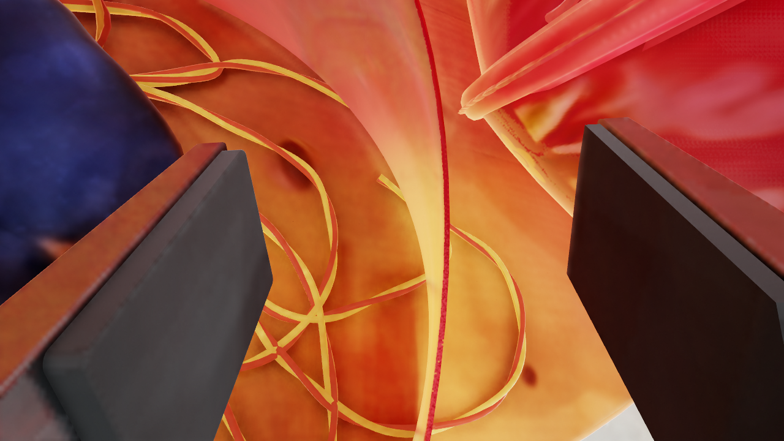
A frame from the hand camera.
Query: how much to nudge the hand left or right for the tangled red yellow string at <314, 313>
Give it in millimetres.
Result: left: 34
Query: Robot, how far forward along the tool axis is the thin curved red strip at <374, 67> from your fingertips (millimetres)?
Result: 95
Query: If I wanted my jaws lined up with the spot at pixel <11, 250>, how far would I slide sideways (millimetres)?
Result: left: 103
Query: sideways offset the thin curved red strip vs gripper
Give it in millimetres.
Result: left: 10
Query: Along the gripper's own up/down axis, how far is the tangled red yellow string at <314, 313> from the gripper's pointing line (millimetres)?
Result: down: 89
